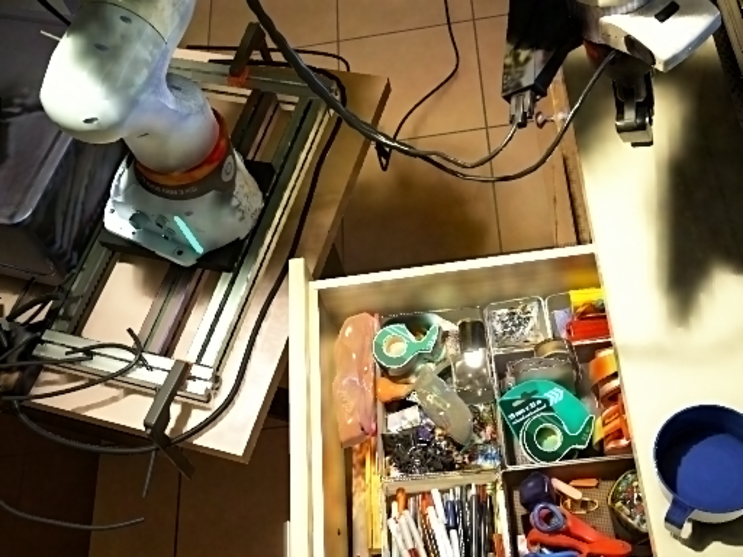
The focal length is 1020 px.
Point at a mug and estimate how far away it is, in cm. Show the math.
Position in the image: (691, 480)
Endpoints: (698, 405), (698, 520)
Size in the image = 520 − 405 = 115 px
Real size ≈ 10.9 cm
Distance = focal length × real size / size in the image = 1020 × 10.9 / 115 = 96.7 cm
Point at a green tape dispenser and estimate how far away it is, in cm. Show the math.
Position in the image: (544, 425)
Endpoints: (531, 381), (568, 450)
Size in the image = √((568 − 531)² + (450 − 381)²) = 78 px
Real size ≈ 9.6 cm
Distance = focal length × real size / size in the image = 1020 × 9.6 / 78 = 125.5 cm
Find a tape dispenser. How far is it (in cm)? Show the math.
Position in the image: (404, 351)
Endpoints: (371, 349), (437, 349)
Size in the image = 437 − 371 = 66 px
Real size ≈ 8.3 cm
Distance = focal length × real size / size in the image = 1020 × 8.3 / 66 = 128.3 cm
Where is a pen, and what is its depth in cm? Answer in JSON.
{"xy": [489, 501], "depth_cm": 119.0}
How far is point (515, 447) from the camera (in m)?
1.261
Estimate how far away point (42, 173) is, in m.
1.291
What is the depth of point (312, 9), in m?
2.753
